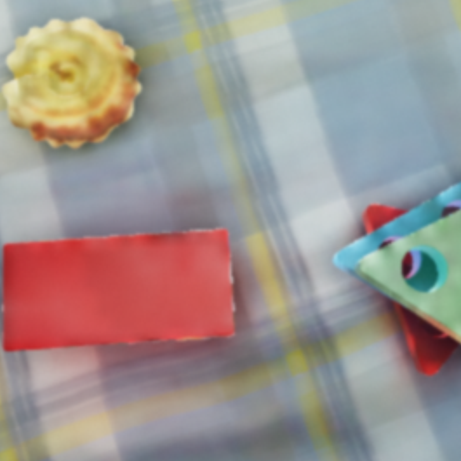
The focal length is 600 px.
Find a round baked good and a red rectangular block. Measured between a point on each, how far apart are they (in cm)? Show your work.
Round baked good: pixel (79, 103), depth ≈ 18.5 cm
Red rectangular block: pixel (190, 273), depth ≈ 15.7 cm
Gap in the image plane ≈ 6.2 cm
Depth gap = 18.5 - 15.7 = 2.8 cm
Straight-line distance = √(gap in the image plane² + depth gap²) = √(6.2² + 2.8²) = 6.8 cm
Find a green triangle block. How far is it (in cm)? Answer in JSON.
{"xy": [378, 270], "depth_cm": 16.1}
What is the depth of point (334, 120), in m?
0.19
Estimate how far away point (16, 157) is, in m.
0.19
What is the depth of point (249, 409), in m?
0.18
